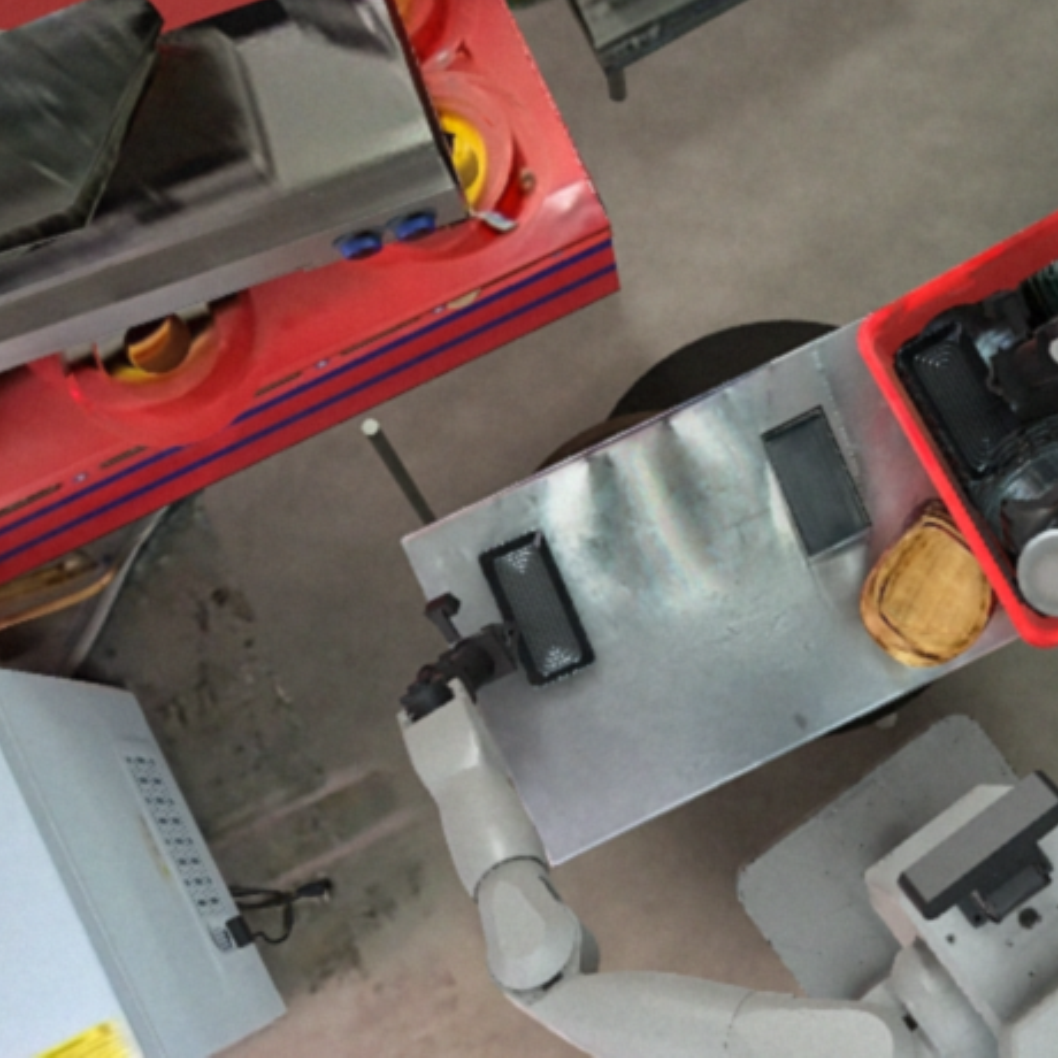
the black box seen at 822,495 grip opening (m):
0.10
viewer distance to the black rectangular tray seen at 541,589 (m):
2.63
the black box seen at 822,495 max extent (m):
0.19
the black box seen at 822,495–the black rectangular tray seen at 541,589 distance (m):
0.42
